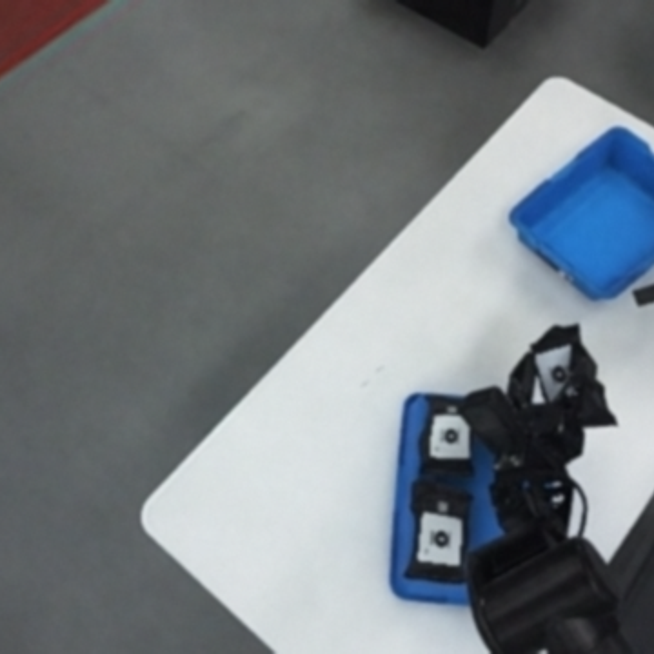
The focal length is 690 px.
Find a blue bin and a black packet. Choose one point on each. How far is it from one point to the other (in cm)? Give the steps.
Blue bin: at (636, 222), depth ≈ 131.0 cm
Black packet: at (442, 516), depth ≈ 95.7 cm
Offset in the image plane ≈ 60.4 cm
Depth offset = 131.0 − 95.7 = 35.3 cm
Total distance = √(offset in the image plane² + depth offset²) = √(60.4² + 35.3²) = 70.0 cm
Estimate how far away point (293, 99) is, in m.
2.449
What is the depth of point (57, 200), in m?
2.233
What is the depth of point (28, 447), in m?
1.873
